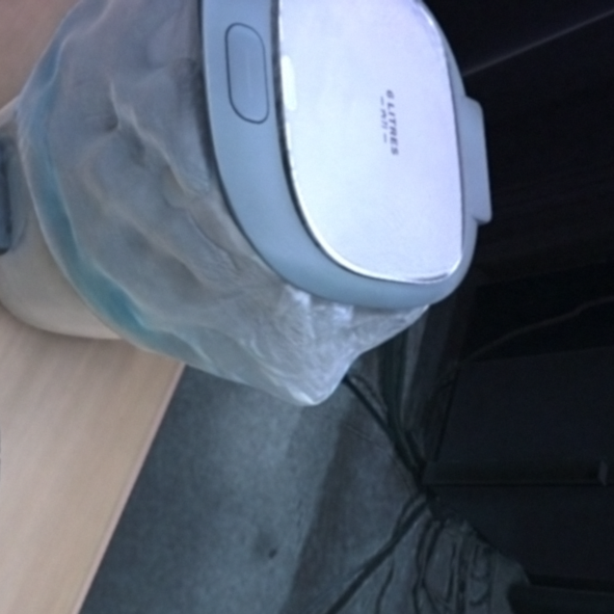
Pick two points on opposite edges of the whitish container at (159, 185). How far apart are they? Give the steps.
True span ≈ 23.7 cm
Edges: (47, 46), (328, 395)
Span in pixels = sqrt((328 - 47)^2 + (395 - 46)^2) = 448 px
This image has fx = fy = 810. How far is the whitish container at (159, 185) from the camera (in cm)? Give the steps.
Distance from the camera = focal length * true span / span in pixels = 810 * 23.7 / 448 = 42.9 cm
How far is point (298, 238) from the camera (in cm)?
36.0
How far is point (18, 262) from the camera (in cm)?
47.5
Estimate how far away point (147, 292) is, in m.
0.394
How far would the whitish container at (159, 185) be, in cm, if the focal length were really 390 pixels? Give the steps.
Distance from the camera = focal length * true span / span in pixels = 390 * 23.7 / 448 = 20.6 cm
